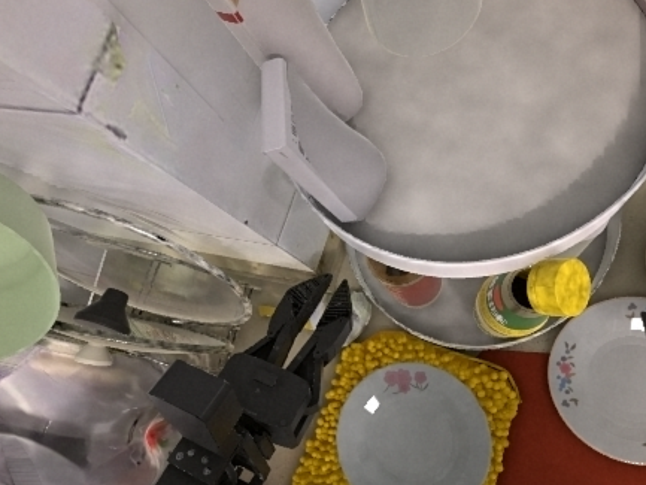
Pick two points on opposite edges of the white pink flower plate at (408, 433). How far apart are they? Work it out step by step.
Physical span ~ 17.3 cm
Opposite edges: (336, 443), (491, 443)
Span in pixels = 491 - 336 = 155 px
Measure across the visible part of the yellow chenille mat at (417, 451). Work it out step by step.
Physical span ~ 20.9 cm
Opposite edges: (321, 417), (496, 480)
Span in pixels = sqrt((496 - 321)**2 + (480 - 417)**2) = 186 px
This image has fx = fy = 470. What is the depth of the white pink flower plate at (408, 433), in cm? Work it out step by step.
Distance from the camera = focal length * physical span / span in pixels = 470 * 17.3 / 155 = 52.5 cm
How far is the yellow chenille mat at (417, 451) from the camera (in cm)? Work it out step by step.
Distance from the camera = focal length * physical span / span in pixels = 470 * 20.9 / 186 = 52.8 cm
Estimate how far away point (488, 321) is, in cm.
38.5
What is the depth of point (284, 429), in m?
0.376
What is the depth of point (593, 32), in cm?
29.6
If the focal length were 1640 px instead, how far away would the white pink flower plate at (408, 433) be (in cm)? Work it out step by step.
Distance from the camera = focal length * physical span / span in pixels = 1640 * 17.3 / 155 = 183.0 cm
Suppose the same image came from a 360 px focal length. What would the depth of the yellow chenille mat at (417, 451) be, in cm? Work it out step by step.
Distance from the camera = focal length * physical span / span in pixels = 360 * 20.9 / 186 = 40.5 cm
